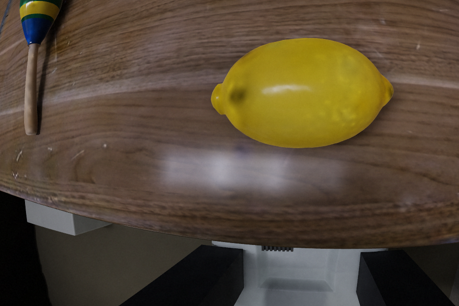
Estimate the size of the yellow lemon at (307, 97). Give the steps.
Real size ≈ 6.4 cm
Opposite edges: (250, 51), (354, 135)
Size in pixels = √((354 - 250)² + (135 - 51)²) = 134 px
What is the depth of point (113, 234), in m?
1.18
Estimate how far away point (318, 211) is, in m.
0.16
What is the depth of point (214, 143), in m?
0.17
